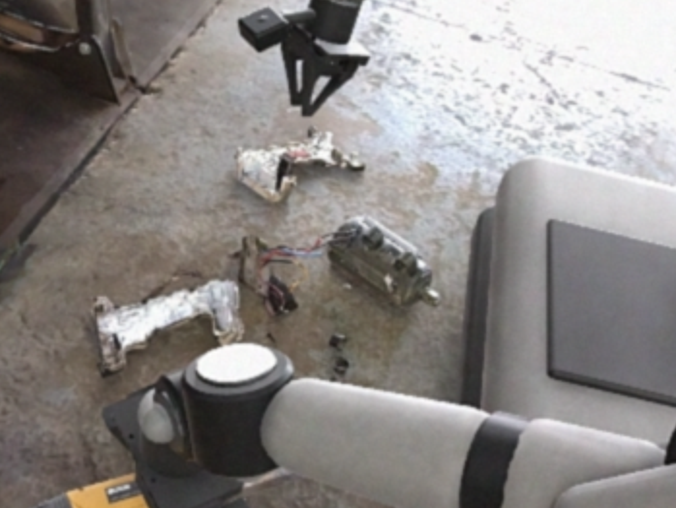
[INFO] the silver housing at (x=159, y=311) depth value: 89 centimeters.
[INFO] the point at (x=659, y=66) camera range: 153 centimeters.
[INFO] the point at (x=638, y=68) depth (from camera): 151 centimeters.
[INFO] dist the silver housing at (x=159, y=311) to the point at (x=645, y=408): 49 centimeters.
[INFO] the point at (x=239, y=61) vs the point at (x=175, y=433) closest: The point at (x=175, y=433).
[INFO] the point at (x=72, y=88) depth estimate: 118 centimeters.
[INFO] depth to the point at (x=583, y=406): 64 centimeters.
